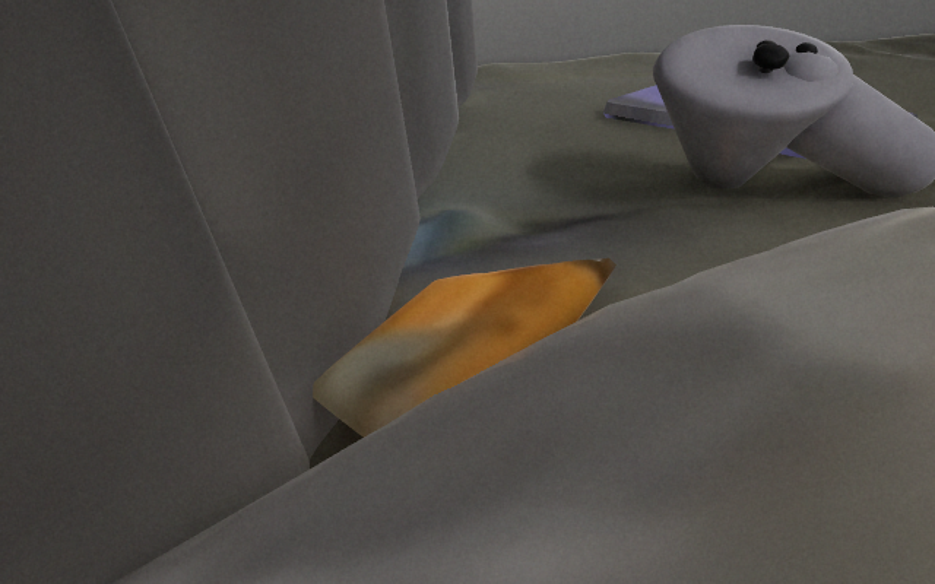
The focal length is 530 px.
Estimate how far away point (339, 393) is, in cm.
14.4
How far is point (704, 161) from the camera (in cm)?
24.6
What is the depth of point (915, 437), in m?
0.061
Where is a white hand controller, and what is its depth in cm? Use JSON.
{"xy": [813, 107], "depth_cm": 20.4}
